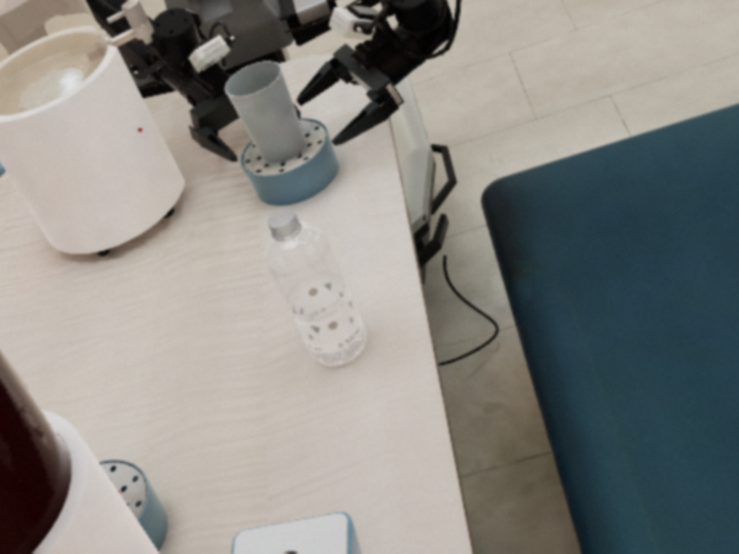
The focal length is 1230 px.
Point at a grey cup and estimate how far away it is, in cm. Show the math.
Location: (263, 81)
Edges: (248, 65), (280, 162)
Size in pixels = √((280 - 248)² + (162 - 65)²) = 102 px
True size ≈ 12.9 cm
Distance = focal length × true size / size in pixels = 1230 × 12.9 / 102 = 155.6 cm
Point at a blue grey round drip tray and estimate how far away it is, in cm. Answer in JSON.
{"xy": [276, 188], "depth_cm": 152.7}
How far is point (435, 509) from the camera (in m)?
1.091
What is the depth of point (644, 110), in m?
2.633
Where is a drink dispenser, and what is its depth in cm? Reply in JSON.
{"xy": [57, 56], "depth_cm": 145.9}
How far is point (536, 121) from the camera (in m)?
2.747
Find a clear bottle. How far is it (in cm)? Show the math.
Location: (312, 261)
Edges: (290, 308), (343, 282)
Size in pixels = √((343 - 290)² + (308 - 282)²) = 59 px
True size ≈ 6.0 cm
Distance = focal length × true size / size in pixels = 1230 × 6.0 / 59 = 125.1 cm
